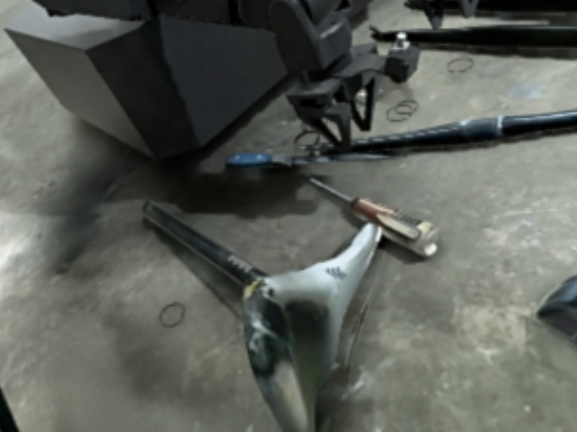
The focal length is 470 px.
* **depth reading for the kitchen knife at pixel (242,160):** 75.9 centimeters
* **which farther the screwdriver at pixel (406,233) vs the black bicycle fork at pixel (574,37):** the black bicycle fork
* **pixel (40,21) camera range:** 86.7 centimeters
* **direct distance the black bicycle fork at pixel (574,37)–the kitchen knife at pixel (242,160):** 48.4 centimeters
